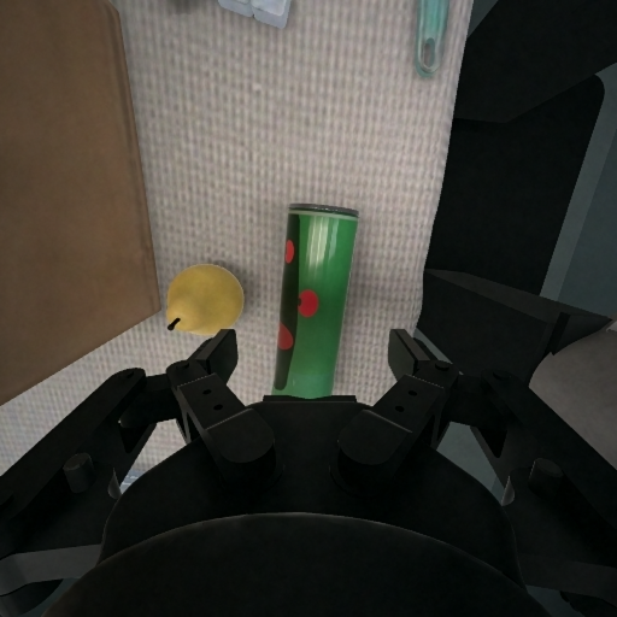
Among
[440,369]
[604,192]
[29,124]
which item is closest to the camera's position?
[440,369]

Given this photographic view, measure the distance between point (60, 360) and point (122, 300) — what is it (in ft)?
0.244

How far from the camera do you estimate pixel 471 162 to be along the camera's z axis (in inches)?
30.16

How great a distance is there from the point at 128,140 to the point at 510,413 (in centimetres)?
34.7

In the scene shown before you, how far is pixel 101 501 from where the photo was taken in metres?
0.062

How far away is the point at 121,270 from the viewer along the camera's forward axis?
253mm

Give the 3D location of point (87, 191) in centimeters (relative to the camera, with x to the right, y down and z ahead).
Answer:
(-17.8, -9.4, 21.3)

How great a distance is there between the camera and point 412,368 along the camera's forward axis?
111 millimetres

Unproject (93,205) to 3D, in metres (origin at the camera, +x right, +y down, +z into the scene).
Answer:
(-0.178, -0.085, 0.219)

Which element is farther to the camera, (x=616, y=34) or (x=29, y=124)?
(x=616, y=34)

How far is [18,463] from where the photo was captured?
0.207ft

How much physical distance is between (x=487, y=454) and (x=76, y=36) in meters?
0.360

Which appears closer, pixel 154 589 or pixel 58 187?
pixel 154 589

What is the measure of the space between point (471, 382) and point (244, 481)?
8.8 centimetres

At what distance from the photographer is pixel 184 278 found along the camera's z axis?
9.68 inches

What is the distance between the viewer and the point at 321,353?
0.845ft

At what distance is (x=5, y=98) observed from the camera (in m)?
0.157
